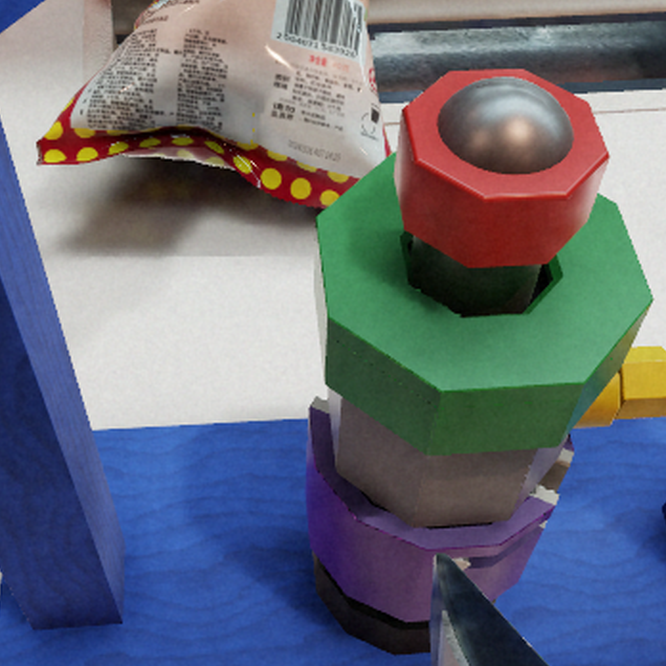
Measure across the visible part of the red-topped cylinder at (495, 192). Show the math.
Physical size ~ 3.4 cm
Endpoints: (398, 196), (598, 188)
Size in pixels = sqrt((598 - 398)**2 + (196 - 188)**2) = 200 px
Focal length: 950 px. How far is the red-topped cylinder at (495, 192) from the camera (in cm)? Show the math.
Depth = focal length * physical size / size in pixels = 950 * 3.4 / 200 = 16.1 cm
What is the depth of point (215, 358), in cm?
35.9
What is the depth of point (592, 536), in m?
0.307
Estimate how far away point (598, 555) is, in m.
0.303
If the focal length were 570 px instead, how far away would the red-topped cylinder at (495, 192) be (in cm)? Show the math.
Depth = focal length * physical size / size in pixels = 570 * 3.4 / 200 = 9.7 cm
